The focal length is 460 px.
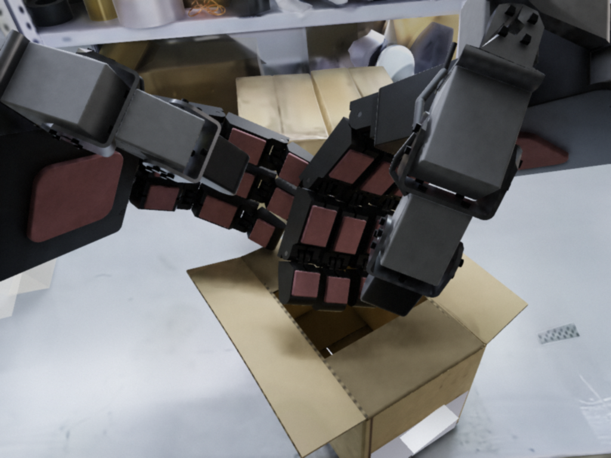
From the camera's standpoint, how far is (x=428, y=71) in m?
0.257

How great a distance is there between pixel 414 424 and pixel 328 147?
232 mm

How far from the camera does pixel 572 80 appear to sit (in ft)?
0.635

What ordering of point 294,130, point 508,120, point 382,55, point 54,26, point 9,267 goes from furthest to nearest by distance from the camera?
point 382,55, point 54,26, point 294,130, point 9,267, point 508,120

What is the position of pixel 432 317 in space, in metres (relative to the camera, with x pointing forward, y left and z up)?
(0.368, -0.102, -0.071)

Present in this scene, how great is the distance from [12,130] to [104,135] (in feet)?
0.174

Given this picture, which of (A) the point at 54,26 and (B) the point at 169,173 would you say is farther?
(A) the point at 54,26

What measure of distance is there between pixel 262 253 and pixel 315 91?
349mm

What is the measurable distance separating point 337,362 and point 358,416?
44 millimetres

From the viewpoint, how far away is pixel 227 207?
1.354 feet

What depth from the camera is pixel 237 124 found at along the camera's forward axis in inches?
14.85

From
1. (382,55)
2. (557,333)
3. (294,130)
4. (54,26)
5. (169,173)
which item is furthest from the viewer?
(382,55)

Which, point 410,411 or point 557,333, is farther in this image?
point 557,333

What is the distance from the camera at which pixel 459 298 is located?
1.238 ft

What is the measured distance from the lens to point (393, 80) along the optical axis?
103.8 centimetres

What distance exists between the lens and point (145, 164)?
9.18 inches

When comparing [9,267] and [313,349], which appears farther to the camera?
[313,349]

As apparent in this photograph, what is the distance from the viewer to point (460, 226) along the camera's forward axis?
0.193 m

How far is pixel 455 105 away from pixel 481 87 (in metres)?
0.013

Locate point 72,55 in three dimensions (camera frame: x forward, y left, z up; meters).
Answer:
(0.215, 0.109, 0.081)

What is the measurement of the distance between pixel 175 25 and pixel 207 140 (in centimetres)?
61.6

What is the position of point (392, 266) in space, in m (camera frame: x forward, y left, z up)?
(0.203, -0.039, -0.017)

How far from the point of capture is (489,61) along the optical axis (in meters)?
0.179
